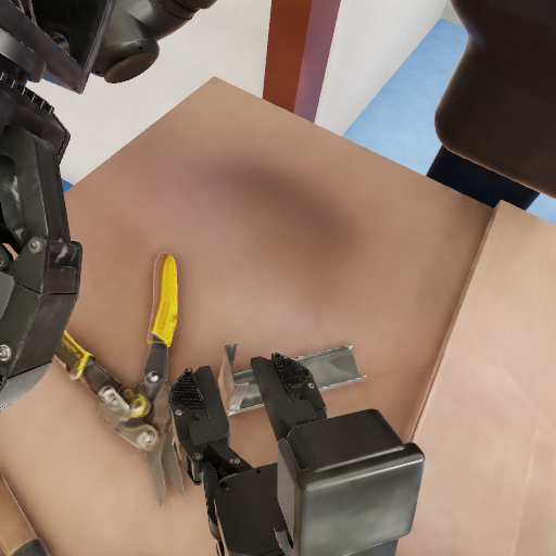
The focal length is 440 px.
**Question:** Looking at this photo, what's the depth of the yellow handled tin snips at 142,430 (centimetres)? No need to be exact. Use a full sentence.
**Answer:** The yellow handled tin snips at 142,430 have a depth from the camera of 37 centimeters.

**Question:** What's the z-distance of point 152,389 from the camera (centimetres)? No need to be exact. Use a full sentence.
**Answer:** From the viewpoint of this photo, point 152,389 is 39 centimeters away.

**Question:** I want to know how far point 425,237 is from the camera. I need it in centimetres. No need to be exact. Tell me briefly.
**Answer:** Measured from the camera, point 425,237 is 55 centimeters away.

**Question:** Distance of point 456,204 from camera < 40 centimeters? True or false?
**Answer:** False

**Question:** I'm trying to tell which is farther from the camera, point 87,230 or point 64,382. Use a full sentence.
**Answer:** Of the two, point 87,230 and point 64,382, the farther is point 87,230.

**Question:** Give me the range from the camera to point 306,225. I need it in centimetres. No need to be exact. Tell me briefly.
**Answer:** Along the camera's viewing axis, point 306,225 is 54 centimeters out.

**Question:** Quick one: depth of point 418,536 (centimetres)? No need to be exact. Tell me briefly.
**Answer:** Point 418,536 sits 35 centimeters from the camera.

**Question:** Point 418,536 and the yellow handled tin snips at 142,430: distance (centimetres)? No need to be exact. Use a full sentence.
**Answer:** Measured point to point, point 418,536 and the yellow handled tin snips at 142,430 are 24 centimeters apart.

